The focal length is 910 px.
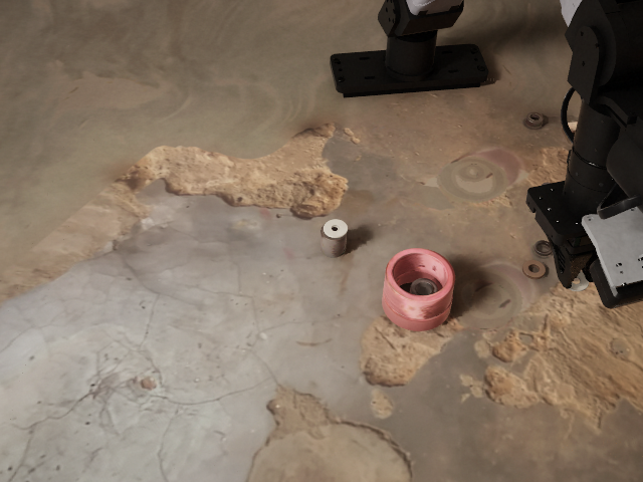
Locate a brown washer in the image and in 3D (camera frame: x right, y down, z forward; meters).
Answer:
(529, 262), at (0.225, 0.023, 0.978)

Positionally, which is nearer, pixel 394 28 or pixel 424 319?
pixel 424 319

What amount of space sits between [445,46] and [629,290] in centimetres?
56.5

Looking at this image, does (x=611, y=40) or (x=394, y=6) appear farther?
(x=394, y=6)

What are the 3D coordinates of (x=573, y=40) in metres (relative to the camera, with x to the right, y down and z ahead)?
(0.195, -0.156, 0.703)

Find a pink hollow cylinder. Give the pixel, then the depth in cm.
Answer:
[397,318], 91.7 cm

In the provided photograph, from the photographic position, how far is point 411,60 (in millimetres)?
1133

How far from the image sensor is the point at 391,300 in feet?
2.97

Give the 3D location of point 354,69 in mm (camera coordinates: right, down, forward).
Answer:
(42, -221, 1168)

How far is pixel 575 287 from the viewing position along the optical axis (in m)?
0.85

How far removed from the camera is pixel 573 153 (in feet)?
2.46

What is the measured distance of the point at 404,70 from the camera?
114.7cm

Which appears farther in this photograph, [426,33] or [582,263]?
[426,33]

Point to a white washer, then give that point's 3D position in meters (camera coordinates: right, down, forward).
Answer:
(344, 229), at (0.024, -0.012, 0.966)

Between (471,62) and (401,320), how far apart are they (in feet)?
1.40

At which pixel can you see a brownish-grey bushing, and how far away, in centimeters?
[337,249], 97.3 centimeters

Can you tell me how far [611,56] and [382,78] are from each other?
0.52m

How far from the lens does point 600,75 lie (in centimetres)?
67.2

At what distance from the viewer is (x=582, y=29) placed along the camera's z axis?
675mm

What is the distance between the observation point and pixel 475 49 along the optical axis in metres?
1.20

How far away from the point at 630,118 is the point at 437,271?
1.019 feet
